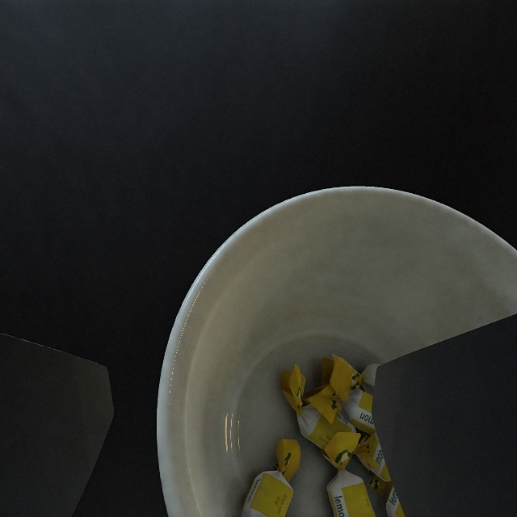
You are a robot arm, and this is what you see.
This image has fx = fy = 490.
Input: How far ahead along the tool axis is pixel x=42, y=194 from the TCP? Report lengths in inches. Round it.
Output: Measured along the approach axis, the fingertips are short of pixel x=42, y=194 by 6 inches.
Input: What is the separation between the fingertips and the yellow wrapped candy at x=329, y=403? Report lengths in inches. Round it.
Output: The straight-line distance between the gripper tips and the yellow wrapped candy at x=329, y=403 is 5 inches.
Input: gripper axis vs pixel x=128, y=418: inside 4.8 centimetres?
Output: nope
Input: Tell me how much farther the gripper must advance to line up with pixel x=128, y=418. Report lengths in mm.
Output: The fingertips would draw even with pixel x=128, y=418 after a forward move of 82 millimetres.
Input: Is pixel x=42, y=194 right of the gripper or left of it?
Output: The side of the gripper that pixel x=42, y=194 is on is the left.
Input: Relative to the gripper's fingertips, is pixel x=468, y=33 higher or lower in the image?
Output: In the image, pixel x=468, y=33 appears higher than the gripper's fingertips.
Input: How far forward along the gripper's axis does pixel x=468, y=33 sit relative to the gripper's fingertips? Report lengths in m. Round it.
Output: The approach-axis offset between the TCP and pixel x=468, y=33 is 0.35 metres.
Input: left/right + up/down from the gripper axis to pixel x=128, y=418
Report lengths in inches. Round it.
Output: The in-plane displacement from the gripper axis to pixel x=128, y=418 amounts to 2 inches left and 3 inches down.
